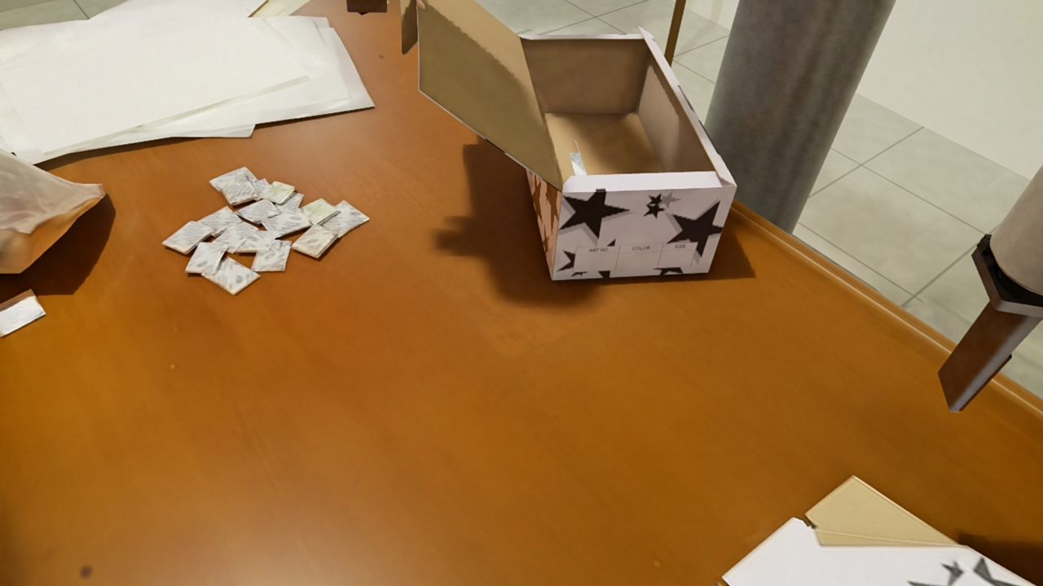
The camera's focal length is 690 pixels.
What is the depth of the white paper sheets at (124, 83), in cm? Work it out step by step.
Physical span: about 28.6 cm
Edges: (18, 113), (272, 42)
Apparent span = sqrt((272 - 18)^2 + (113 - 42)^2) = 264 px
Depth = focal length * physical span / apparent span = 690 * 28.6 / 264 = 74.8 cm
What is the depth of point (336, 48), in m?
0.89
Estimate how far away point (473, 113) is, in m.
0.52
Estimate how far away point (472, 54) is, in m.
0.59
